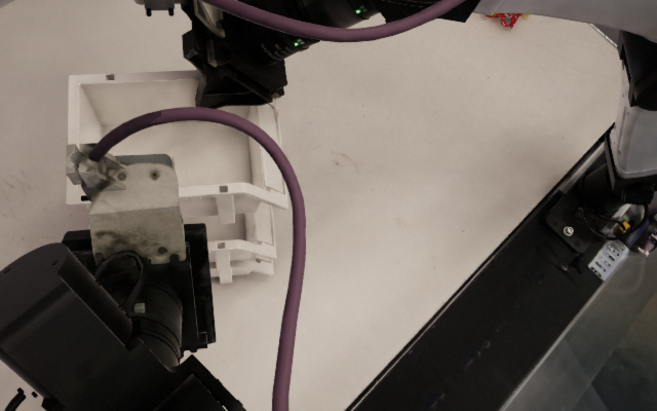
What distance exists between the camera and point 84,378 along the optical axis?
0.264 meters

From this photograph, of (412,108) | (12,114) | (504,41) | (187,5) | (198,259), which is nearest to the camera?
(198,259)

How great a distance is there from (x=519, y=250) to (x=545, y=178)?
4.78 inches

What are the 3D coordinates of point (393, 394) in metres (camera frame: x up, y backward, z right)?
(-0.229, -0.695, 0.079)

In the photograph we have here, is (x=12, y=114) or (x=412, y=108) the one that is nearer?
(x=12, y=114)

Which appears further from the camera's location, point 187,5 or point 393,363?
point 393,363

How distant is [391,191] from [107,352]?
0.558m

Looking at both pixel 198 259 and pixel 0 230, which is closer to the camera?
pixel 198 259

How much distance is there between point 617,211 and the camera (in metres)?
0.816

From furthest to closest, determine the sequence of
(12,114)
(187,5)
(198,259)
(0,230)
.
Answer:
(12,114) → (0,230) → (187,5) → (198,259)

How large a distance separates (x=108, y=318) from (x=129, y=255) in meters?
0.075

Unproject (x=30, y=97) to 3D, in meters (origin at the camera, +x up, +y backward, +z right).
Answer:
(0.141, -0.748, -0.390)

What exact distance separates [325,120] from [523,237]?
32.0 centimetres

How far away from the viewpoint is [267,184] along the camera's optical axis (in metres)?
0.513

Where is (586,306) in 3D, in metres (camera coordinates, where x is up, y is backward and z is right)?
(-0.137, -0.775, 0.350)

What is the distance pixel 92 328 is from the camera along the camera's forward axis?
0.262m

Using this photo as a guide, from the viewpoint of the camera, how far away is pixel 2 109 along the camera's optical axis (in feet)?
2.414

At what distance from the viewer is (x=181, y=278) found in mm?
394

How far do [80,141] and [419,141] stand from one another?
0.482 meters

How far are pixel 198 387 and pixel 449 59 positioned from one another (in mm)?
732

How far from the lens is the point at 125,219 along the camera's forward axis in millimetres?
357

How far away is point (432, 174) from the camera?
805 mm

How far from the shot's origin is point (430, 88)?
85.4 cm
